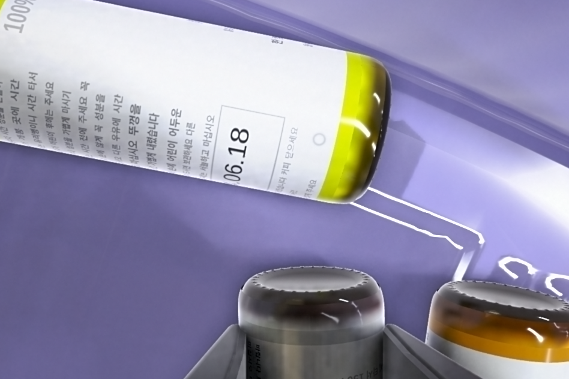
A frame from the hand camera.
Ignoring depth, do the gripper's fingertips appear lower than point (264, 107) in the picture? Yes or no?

yes

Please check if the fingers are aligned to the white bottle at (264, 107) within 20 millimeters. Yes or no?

no

